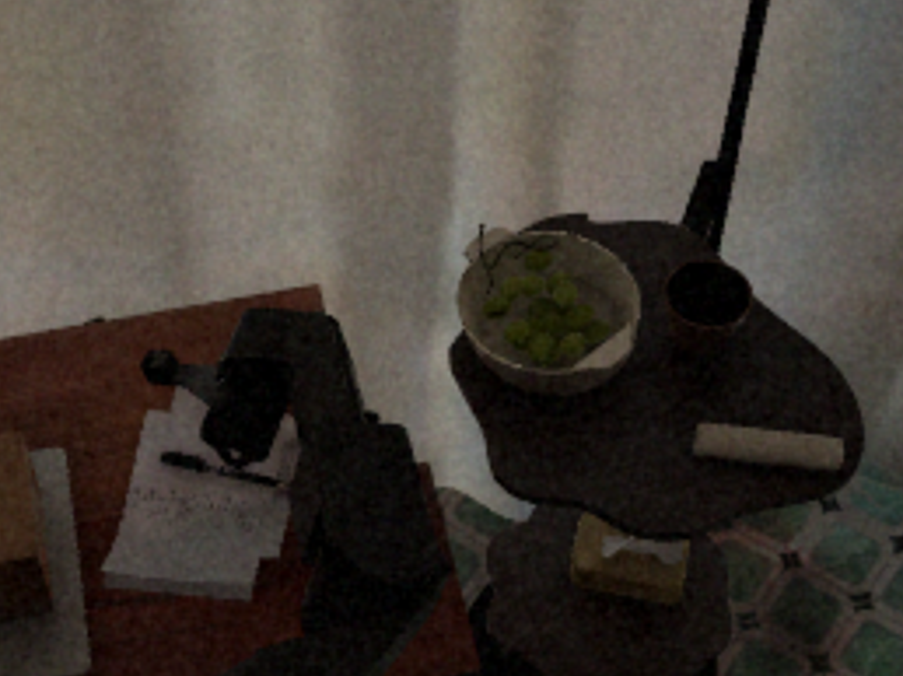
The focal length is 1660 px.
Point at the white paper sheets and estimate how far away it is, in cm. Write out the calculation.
Location: (215, 537)
Edge pixels: (130, 483), (286, 528)
Size in pixels = sqrt((286 - 130)^2 + (528 - 483)^2) = 162 px
Physical size: about 17.0 cm
Depth = focal length * physical size / size in pixels = 1660 * 17.0 / 162 = 174.2 cm
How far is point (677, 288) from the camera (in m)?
1.570
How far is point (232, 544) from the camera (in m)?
1.654
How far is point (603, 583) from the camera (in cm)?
194.7
